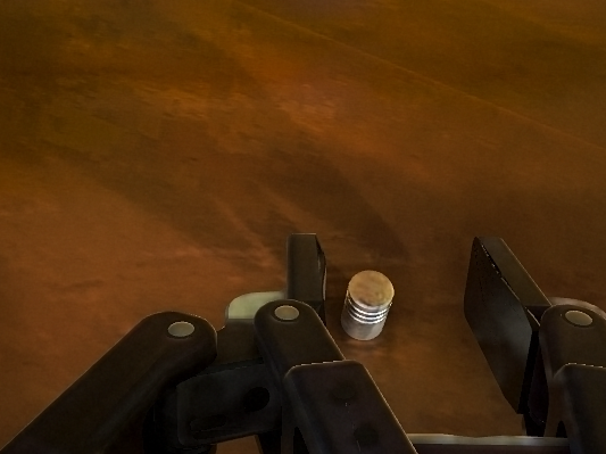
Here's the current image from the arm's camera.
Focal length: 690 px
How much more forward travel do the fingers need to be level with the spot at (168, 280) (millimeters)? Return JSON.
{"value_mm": 8}
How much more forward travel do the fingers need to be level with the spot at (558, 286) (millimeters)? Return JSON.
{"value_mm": 11}
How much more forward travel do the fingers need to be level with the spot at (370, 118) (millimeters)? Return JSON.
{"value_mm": 60}
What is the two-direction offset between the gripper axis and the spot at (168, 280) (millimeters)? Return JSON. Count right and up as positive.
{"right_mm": -56, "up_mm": -7}
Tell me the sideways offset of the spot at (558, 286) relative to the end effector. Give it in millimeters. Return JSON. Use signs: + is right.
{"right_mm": 48}
